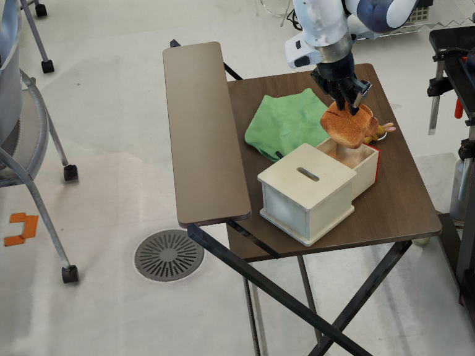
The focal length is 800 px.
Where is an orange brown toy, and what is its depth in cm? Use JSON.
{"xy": [336, 120], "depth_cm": 169.6}
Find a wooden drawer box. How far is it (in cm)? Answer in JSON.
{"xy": [318, 205], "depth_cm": 161.1}
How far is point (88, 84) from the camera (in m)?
3.406
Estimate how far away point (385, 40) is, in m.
3.476
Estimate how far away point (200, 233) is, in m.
1.562
